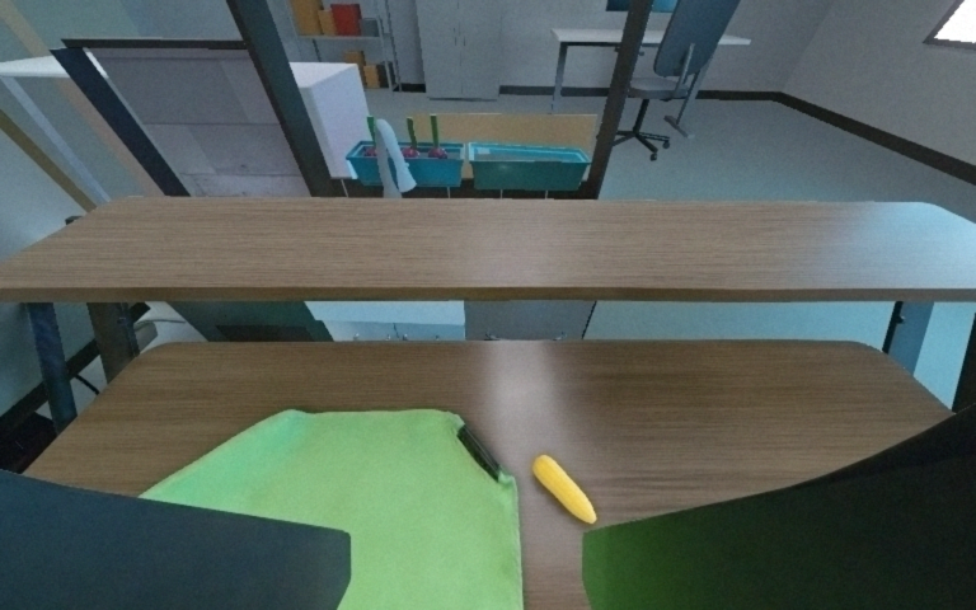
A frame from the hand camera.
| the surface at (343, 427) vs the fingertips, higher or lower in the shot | higher |
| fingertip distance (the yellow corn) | 17.5 centimetres |
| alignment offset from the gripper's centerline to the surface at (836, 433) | 30.8 centimetres to the right, then 6.2 centimetres down |
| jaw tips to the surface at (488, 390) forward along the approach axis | 21.7 centimetres |
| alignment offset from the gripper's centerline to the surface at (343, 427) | 11.9 centimetres to the left, then 5.6 centimetres down |
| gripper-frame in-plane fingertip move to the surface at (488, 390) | 0.6 centimetres to the right, then 3.3 centimetres down |
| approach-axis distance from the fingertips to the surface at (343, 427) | 18.8 centimetres |
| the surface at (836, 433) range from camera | 26.4 centimetres |
